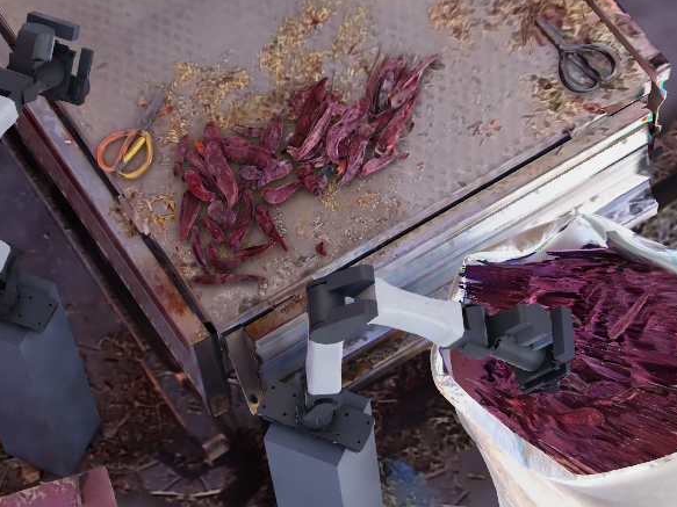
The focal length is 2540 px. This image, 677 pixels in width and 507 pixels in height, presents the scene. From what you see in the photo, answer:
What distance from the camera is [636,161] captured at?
481.0cm

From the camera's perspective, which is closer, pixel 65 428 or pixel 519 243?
pixel 519 243

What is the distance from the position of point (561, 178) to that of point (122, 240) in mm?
819

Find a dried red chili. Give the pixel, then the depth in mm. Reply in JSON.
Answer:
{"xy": [317, 99], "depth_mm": 4698}

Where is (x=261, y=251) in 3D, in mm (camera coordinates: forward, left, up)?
(4542, 137, 4)

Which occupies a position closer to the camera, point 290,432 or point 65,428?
point 290,432

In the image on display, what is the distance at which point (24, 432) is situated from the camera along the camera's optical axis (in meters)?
4.873

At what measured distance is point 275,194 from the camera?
4.613 meters

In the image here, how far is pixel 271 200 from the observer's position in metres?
4.610

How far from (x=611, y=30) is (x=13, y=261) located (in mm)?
1227

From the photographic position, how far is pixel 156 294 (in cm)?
456.1

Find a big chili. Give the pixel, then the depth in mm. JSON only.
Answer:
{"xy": [225, 181], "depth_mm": 4616}

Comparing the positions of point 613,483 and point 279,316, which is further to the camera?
point 279,316

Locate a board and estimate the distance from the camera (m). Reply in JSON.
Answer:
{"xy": [50, 131], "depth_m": 4.751}

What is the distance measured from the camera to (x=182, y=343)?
472.3 centimetres

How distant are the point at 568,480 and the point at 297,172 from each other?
32.59 inches

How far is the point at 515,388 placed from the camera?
433.4 cm

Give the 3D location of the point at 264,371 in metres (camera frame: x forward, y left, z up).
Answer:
(4.616, 0.135, -0.216)

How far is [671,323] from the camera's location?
437.7cm

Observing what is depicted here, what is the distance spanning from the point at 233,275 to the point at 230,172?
0.211 m
